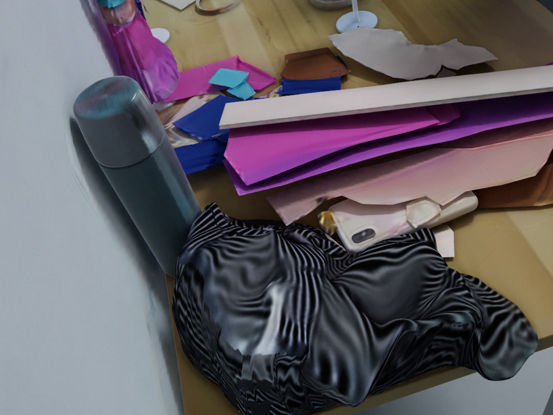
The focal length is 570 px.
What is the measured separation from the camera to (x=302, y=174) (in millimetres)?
612

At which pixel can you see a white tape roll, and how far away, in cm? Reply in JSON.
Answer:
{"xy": [345, 3], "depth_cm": 90.2}

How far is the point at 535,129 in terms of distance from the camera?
64.0cm

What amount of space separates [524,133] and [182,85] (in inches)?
18.87

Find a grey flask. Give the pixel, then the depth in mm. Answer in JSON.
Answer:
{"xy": [149, 181], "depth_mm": 504}

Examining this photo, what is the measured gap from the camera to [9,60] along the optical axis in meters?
0.379

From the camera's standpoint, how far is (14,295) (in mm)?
283

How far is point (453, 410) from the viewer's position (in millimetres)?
1194

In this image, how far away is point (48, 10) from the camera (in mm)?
517

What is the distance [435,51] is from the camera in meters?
0.763

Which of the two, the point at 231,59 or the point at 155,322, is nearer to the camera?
the point at 155,322

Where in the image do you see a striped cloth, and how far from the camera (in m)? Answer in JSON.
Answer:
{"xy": [406, 321], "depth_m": 0.455}

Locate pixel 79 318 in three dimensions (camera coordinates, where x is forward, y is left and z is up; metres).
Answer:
(0.357, 0.124, -0.069)

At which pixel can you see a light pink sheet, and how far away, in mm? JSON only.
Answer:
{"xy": [474, 152], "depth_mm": 621}

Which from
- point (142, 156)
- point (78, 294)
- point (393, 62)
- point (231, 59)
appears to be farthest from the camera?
point (231, 59)

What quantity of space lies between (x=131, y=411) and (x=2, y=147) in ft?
0.655

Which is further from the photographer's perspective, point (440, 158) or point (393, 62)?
point (393, 62)

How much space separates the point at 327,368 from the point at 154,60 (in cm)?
47.6

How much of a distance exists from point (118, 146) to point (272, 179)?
0.633 ft

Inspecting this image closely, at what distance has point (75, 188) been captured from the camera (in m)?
0.432

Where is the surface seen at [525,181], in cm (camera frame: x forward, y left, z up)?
(60.6, -26.5, 2.8)
